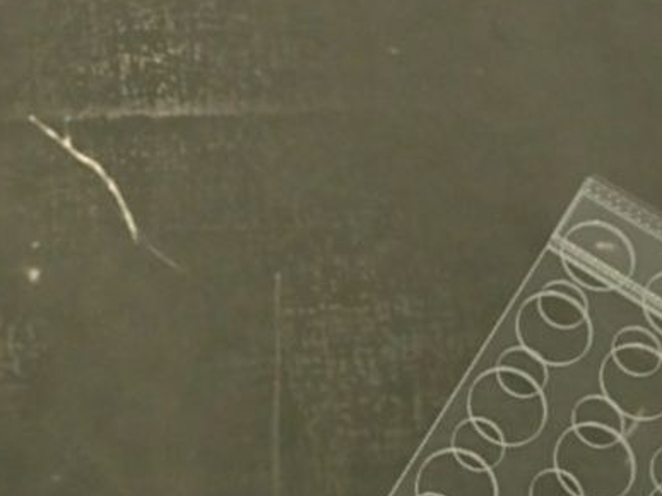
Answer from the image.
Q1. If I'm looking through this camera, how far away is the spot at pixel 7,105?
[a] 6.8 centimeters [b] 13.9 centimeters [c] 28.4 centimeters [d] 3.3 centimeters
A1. c

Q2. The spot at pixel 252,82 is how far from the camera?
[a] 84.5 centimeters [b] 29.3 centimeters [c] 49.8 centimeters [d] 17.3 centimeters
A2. b

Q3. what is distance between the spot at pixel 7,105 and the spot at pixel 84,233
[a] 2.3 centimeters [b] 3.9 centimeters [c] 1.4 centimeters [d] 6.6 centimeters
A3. b

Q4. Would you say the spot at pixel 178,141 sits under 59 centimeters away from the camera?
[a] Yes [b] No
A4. a

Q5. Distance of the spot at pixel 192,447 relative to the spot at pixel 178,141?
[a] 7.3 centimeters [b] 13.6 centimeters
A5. a

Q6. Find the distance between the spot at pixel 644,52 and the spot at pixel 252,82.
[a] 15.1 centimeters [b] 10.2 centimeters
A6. b

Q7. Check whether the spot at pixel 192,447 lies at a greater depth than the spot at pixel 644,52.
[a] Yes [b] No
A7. b

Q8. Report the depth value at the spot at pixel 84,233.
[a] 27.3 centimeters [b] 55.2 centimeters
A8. a

